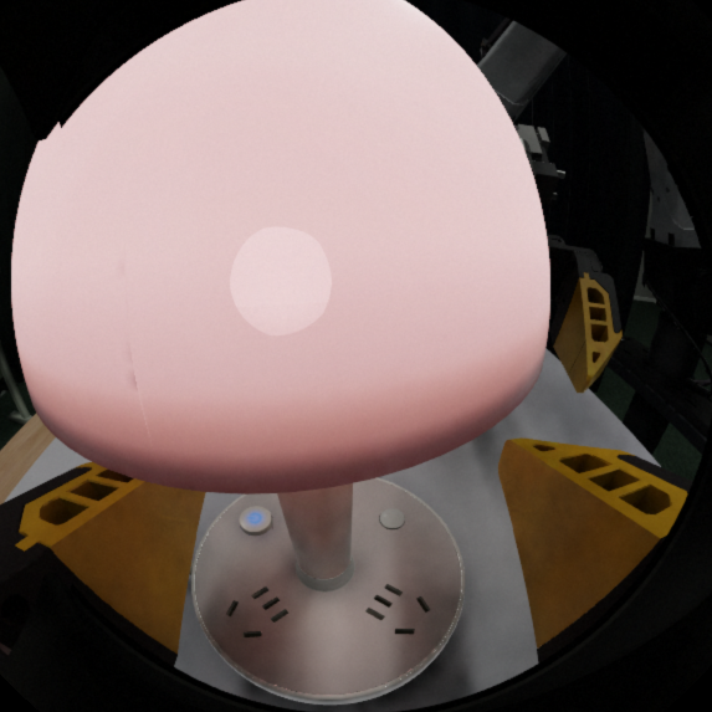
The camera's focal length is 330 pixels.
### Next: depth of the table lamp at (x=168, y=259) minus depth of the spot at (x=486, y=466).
-7.3 inches.

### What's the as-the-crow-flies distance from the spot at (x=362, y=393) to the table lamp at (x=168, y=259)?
0.5 inches.

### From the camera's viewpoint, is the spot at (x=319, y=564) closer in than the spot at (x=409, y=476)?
Yes.

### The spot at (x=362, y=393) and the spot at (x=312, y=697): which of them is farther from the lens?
The spot at (x=312, y=697).

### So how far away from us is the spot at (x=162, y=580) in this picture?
2.4 inches.

